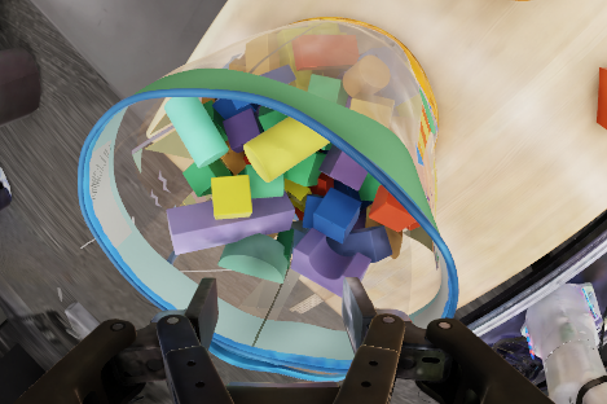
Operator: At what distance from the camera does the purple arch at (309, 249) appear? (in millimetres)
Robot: 362 millimetres
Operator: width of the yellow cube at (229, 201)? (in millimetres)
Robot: 36 millimetres
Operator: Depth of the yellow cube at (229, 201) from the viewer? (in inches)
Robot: 13.2 inches
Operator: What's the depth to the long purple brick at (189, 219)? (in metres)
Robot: 0.358 metres
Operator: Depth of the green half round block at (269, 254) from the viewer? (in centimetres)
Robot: 37.9 centimetres
